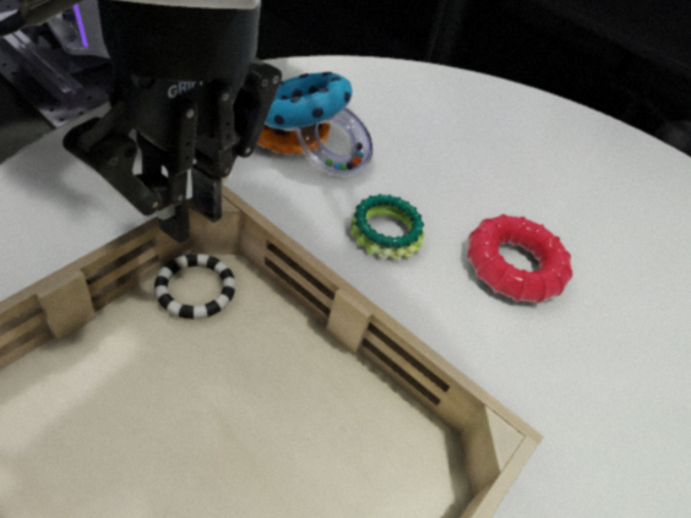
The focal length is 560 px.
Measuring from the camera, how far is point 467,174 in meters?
0.595

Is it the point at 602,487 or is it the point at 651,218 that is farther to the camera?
the point at 651,218

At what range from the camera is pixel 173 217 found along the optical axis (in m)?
0.356

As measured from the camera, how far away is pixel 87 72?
0.767 metres

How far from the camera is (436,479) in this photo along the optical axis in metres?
0.369

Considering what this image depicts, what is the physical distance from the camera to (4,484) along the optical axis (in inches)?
12.69

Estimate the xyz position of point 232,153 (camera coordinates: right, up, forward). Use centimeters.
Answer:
(-7.2, 6.7, 35.3)

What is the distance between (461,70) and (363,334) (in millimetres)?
476

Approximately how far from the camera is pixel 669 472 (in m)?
0.405

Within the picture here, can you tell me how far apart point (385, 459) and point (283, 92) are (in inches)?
14.41

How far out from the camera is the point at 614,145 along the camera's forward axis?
2.241 ft

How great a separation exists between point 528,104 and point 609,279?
0.285 metres

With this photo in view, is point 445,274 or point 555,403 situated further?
point 445,274

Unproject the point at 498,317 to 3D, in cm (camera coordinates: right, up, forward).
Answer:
(12.9, -5.0, 47.3)

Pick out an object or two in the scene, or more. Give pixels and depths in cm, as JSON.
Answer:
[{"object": "blue donut toy", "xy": [322, 93], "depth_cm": 51.2}, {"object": "red donut toy", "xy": [532, 236], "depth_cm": 51.3}, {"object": "green plastic ring", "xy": [396, 201], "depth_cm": 51.3}, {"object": "lime green donut toy", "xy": [401, 252], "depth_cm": 48.6}]

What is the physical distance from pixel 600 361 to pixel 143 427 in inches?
14.05

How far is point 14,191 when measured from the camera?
47.2 centimetres

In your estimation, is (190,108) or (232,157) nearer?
(190,108)
